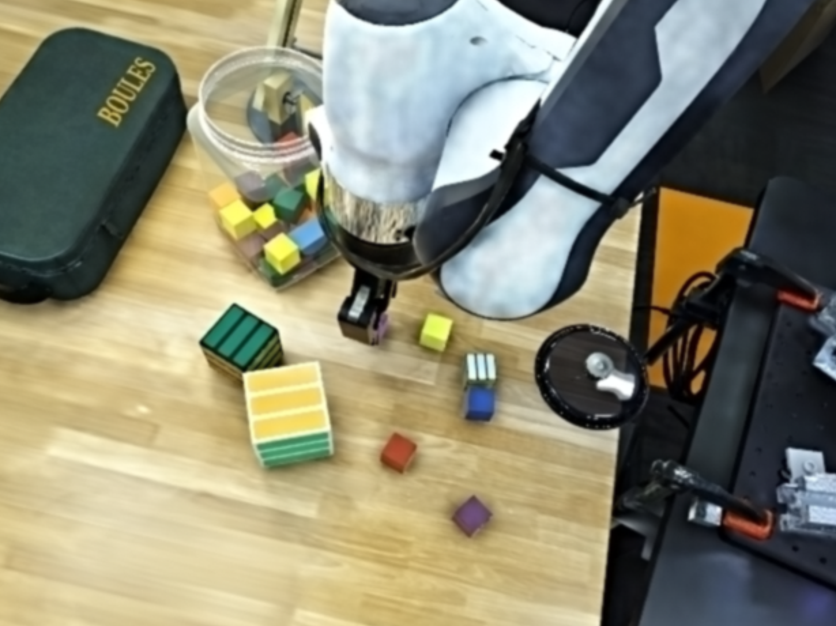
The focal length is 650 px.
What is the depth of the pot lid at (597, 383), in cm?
67.8
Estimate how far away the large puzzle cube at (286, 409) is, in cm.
63.6
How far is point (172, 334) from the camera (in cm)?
67.5
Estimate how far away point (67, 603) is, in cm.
56.4
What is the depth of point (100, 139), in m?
0.676
